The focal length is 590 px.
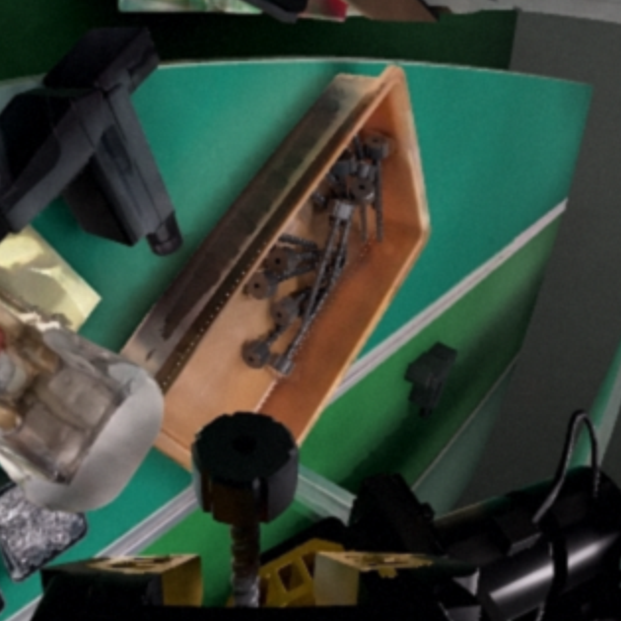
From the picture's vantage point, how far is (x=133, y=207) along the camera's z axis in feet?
1.073

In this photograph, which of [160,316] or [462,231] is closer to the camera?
[160,316]

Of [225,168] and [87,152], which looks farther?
[225,168]

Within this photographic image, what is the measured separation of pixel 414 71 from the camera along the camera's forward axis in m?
0.660

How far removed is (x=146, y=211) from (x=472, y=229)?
0.834m

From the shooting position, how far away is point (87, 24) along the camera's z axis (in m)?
1.037

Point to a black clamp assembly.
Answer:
(18, 162)

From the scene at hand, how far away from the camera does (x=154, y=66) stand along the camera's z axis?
0.303 meters

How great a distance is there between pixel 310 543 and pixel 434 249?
759mm

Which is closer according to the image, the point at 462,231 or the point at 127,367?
the point at 127,367

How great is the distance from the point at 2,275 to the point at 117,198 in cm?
8.1

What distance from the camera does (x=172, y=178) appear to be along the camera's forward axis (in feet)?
1.347

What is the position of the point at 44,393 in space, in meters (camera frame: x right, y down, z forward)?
(-0.125, 0.037, 0.256)

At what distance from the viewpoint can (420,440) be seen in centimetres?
135.3

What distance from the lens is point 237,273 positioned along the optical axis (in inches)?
16.33

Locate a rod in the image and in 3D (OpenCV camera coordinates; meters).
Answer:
(229, 458), at (-0.018, 0.033, 0.130)

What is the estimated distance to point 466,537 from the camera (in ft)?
0.732

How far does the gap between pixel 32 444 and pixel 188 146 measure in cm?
24.8

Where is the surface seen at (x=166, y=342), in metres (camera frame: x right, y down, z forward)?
(-0.103, 0.022, 0.413)
